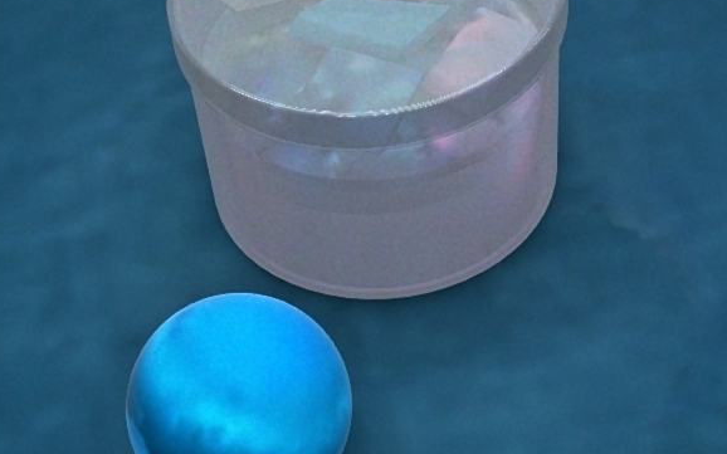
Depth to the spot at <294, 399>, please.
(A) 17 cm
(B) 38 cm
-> B
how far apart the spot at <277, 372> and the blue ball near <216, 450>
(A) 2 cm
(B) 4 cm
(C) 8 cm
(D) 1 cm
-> A
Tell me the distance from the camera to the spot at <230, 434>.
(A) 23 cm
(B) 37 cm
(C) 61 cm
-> B
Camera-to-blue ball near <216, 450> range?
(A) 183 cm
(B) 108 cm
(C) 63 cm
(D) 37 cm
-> D
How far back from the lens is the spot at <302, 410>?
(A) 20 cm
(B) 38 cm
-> B
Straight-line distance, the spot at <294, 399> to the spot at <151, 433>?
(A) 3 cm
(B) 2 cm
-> A
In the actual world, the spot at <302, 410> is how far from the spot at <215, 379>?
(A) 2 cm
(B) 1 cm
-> A
